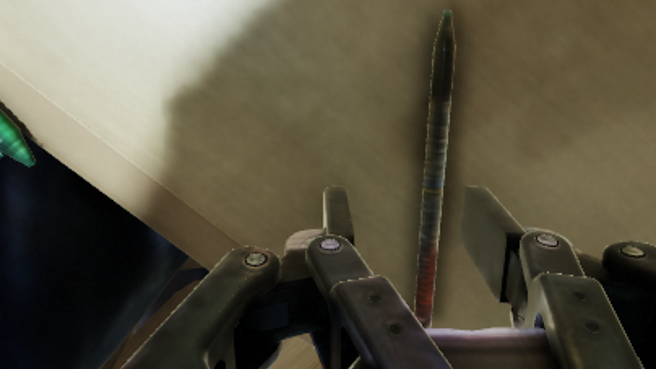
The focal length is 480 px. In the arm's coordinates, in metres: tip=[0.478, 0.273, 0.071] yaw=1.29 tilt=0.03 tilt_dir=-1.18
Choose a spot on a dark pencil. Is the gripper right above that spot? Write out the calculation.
Dark pencil: pixel (444, 41)
Going straight down, the gripper lands at: (392, 178)
Gap right in the picture ≈ 0.014 m
Gap up in the picture ≈ 0.056 m
Picture right, in the arm's axes = (cos(yaw), sin(yaw)) = (cos(1.29), sin(1.29)) = (0.277, 0.961)
Picture up, in the arm's axes = (-sin(yaw), cos(yaw)) = (-0.961, 0.277)
Move = gap right · picture right + gap up · picture up = 0.014 · (0.277, 0.961) + 0.056 · (-0.961, 0.277) = (-0.050, 0.029) m
Target = tip + move = (0.478, 0.273) + (-0.050, 0.029) = (0.428, 0.302) m
Length of the move = √((-0.050)² + 0.029²) = 0.058 m
Lined up (within 0.02 m)? 0.058 ≥ 0.02, so no
